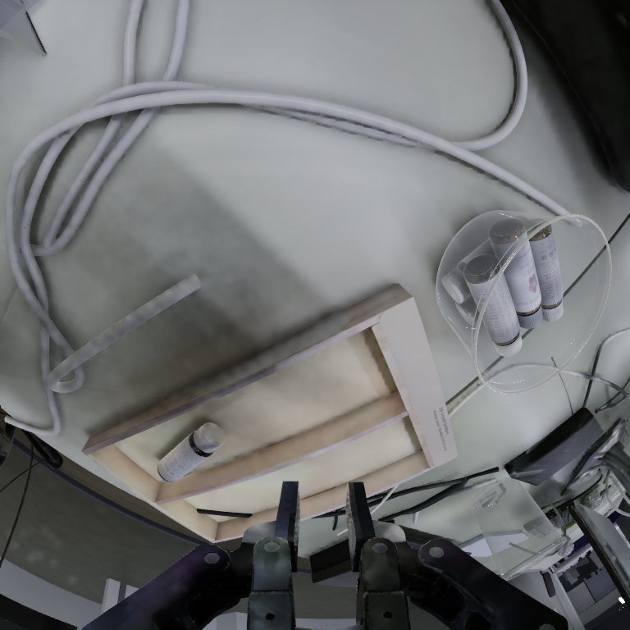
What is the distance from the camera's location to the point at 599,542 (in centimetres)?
25.7

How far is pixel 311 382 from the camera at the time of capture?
23.7 cm

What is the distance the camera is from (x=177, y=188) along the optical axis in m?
0.16

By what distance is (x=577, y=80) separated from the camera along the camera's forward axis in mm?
133

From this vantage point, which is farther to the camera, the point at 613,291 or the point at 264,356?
the point at 613,291

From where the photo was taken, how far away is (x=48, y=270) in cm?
16.8

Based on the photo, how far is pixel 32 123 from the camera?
0.12 meters

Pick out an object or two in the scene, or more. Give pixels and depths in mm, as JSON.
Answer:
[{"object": "clear round container", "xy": [483, 237], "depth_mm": 168}, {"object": "white cables", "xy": [143, 315], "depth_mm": 144}, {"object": "black box", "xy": [564, 451], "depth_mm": 346}]

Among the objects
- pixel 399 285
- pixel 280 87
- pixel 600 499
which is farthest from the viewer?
pixel 600 499

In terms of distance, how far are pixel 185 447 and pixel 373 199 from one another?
22.5cm

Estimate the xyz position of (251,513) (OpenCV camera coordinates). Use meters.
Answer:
(-0.072, 0.226, 0.315)

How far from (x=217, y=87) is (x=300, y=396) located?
0.702 ft

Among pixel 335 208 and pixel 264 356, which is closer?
pixel 335 208

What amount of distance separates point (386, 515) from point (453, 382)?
9.08 inches

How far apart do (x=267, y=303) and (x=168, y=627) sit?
7.11 inches

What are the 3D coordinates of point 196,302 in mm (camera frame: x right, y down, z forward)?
(-76, -8, 197)

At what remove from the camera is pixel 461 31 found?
0.14 meters

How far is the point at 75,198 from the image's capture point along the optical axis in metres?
0.15
